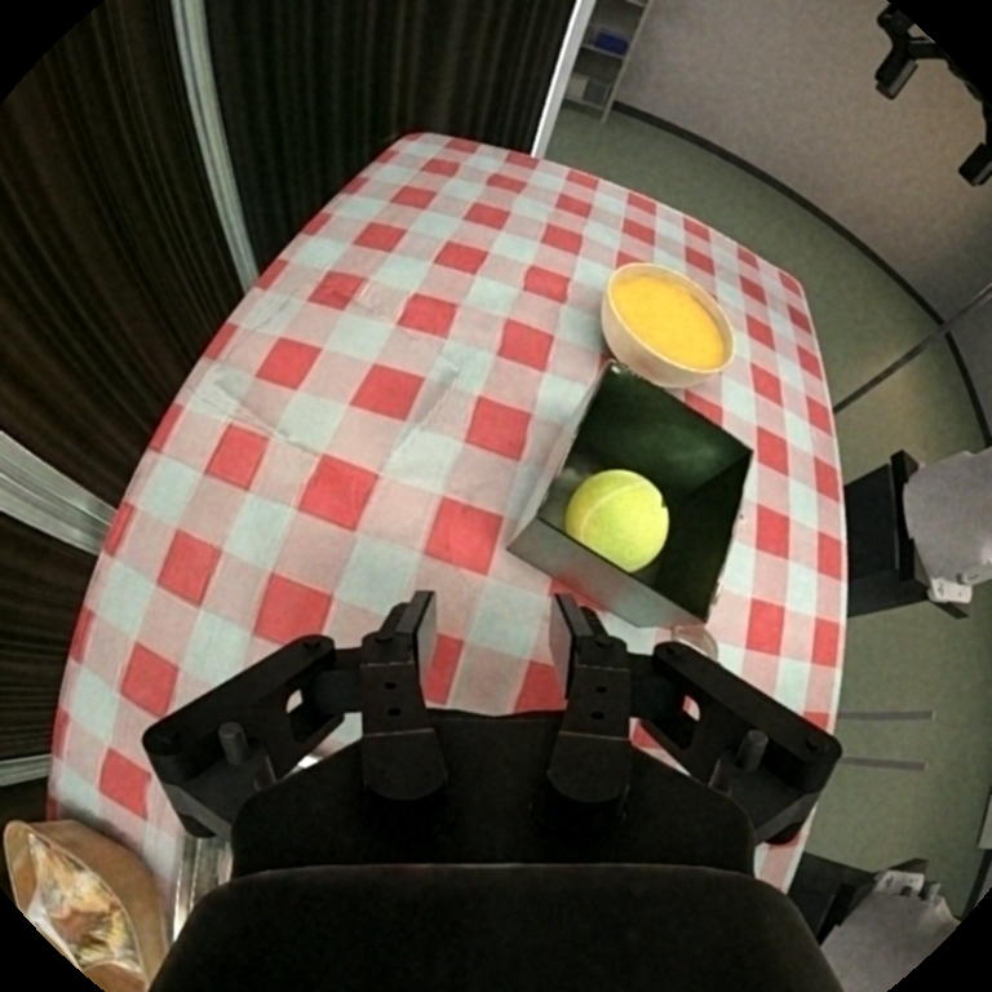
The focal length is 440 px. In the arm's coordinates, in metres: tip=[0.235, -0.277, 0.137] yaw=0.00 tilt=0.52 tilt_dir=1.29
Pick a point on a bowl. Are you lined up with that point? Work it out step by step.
Bowl: at (650, 364)
Going straight down, the gripper lands at: (462, 632)
Error right in the picture: about 0.122 m
Error up in the picture: about 0.179 m
Picture right, in the arm's axes = (cos(yaw), sin(yaw)) = (cos(0.00), sin(0.00)) = (1.000, 0.000)
Picture up, in the arm's axes = (-sin(yaw), cos(yaw)) = (0.000, 1.000)
Move = error right * picture right + error up * picture up = 0.122 * (1.000, 0.000) + 0.179 * (0.000, 1.000) = (0.122, 0.179) m
New position = tip + move = (0.235, -0.277) + (0.122, 0.179) = (0.357, -0.098) m
Length of the move = sqrt(0.122^2 + 0.179^2) = 0.217 m
Lined up (within 0.02 m)? 0.217 >= 0.02, so no
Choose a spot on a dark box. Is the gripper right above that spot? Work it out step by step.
Dark box: at (708, 483)
Going straight down, the gripper lands at: (462, 632)
Error right in the picture: about 0.157 m
Error up in the picture: about 0.093 m
Picture right, in the arm's axes = (cos(yaw), sin(yaw)) = (cos(0.00), sin(0.00)) = (1.000, 0.000)
Picture up, in the arm's axes = (-sin(yaw), cos(yaw)) = (0.000, 1.000)
Move = error right * picture right + error up * picture up = 0.157 * (1.000, 0.000) + 0.093 * (0.000, 1.000) = (0.157, 0.093) m
New position = tip + move = (0.235, -0.277) + (0.157, 0.093) = (0.392, -0.184) m
Length of the move = sqrt(0.157^2 + 0.093^2) = 0.182 m
Lined up (within 0.02 m)? 0.182 >= 0.02, so no
